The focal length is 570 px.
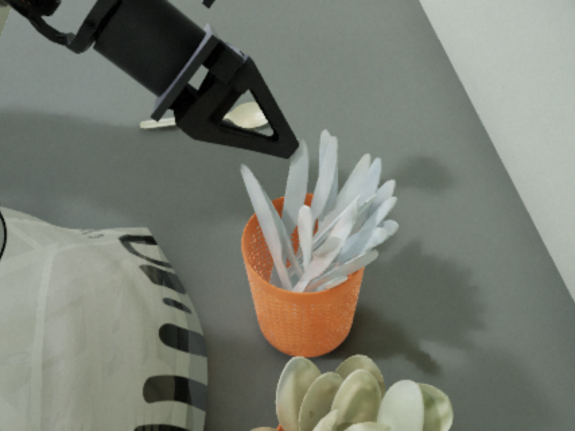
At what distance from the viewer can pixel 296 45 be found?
757 millimetres

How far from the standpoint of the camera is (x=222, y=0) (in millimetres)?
836

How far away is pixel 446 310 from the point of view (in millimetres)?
494

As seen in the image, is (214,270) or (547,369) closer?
(547,369)

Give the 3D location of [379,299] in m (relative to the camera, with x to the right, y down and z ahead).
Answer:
(0.081, 0.075, 0.503)

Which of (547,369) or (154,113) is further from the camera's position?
(547,369)

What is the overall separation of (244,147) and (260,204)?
4.4 cm

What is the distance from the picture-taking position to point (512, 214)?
0.56 metres

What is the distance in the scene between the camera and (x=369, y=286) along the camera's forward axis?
512 mm

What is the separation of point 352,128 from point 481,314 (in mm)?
259

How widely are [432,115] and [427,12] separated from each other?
0.696ft

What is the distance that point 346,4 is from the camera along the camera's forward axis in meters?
0.82

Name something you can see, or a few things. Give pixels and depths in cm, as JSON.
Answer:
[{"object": "orange cup", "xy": [275, 315], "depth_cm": 42.2}, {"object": "knife", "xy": [296, 162], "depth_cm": 42.9}]

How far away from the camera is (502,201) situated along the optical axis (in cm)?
57.2

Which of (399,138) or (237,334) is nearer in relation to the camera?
(237,334)

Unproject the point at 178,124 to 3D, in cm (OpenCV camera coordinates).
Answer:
(-7.4, -6.2, 38.2)

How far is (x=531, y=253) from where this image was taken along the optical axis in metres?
0.53

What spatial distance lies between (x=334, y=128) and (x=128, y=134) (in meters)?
0.24
